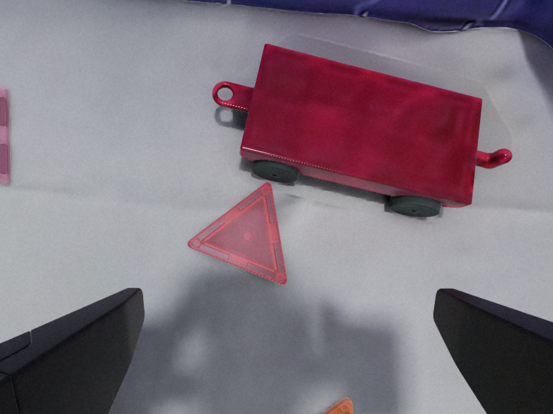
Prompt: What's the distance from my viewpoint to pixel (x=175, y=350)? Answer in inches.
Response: 9.2 inches from the camera.

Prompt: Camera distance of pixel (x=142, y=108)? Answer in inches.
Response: Around 10.3 inches.

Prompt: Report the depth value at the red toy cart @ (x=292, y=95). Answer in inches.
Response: Depth: 9.3 inches.

